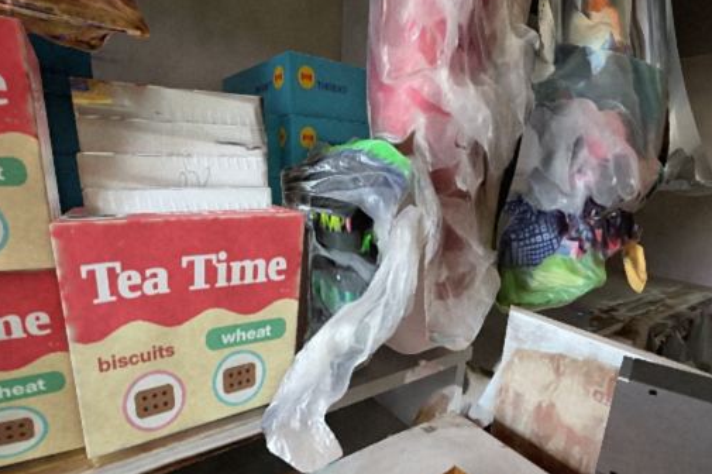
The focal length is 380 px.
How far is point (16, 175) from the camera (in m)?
0.23
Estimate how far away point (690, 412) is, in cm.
23.3
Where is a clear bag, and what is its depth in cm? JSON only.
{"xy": [333, 193], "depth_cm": 34.7}
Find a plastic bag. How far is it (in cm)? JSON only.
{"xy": [532, 256], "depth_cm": 52.0}
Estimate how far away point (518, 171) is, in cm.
49.2
